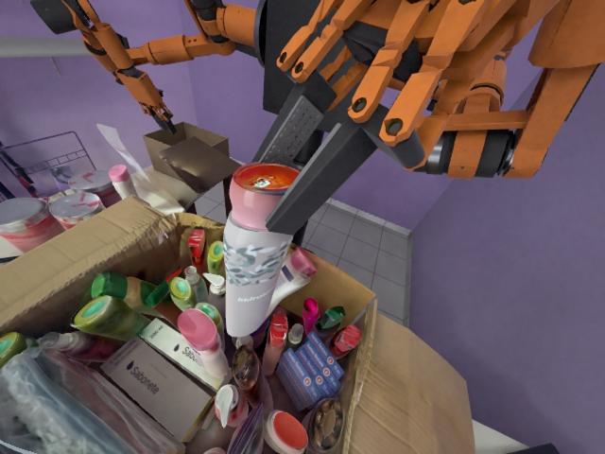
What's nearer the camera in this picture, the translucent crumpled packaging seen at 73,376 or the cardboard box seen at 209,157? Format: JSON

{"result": "translucent crumpled packaging"}

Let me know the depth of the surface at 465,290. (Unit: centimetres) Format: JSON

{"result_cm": 116.4}

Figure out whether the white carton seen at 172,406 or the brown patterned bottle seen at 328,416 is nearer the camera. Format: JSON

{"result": "brown patterned bottle"}

